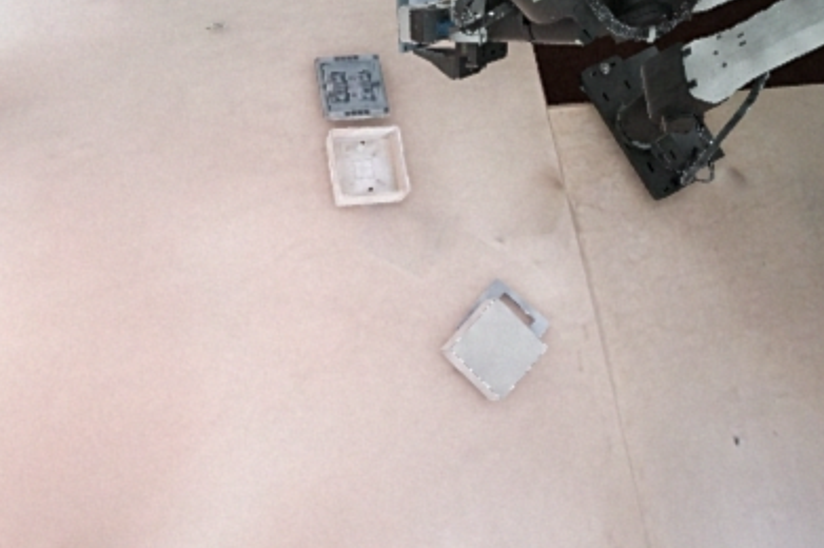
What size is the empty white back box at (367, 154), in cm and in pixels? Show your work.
Actual span ≈ 9.5 cm
Opposite edges: (365, 126), (371, 201)
Span in the image = sqrt((371 - 365)^2 + (201 - 126)^2) = 75 px
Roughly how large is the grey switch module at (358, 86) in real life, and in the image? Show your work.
Actual span ≈ 8.3 cm
Opposite edges: (318, 90), (383, 84)
Span in the image = sqrt((383 - 318)^2 + (90 - 84)^2) = 65 px
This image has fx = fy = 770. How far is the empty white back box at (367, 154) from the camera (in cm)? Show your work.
Distance = focal length * actual span / span in the image = 770 * 9.5 / 75 = 97.5 cm
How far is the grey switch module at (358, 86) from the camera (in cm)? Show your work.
Distance = focal length * actual span / span in the image = 770 * 8.3 / 65 = 98.3 cm
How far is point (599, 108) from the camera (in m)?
1.015
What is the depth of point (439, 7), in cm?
73.4
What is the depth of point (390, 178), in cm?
94.5
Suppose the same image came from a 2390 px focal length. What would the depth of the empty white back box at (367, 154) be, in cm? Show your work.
Distance = focal length * actual span / span in the image = 2390 * 9.5 / 75 = 302.7 cm
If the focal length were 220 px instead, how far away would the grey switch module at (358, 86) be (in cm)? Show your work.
Distance = focal length * actual span / span in the image = 220 * 8.3 / 65 = 28.1 cm
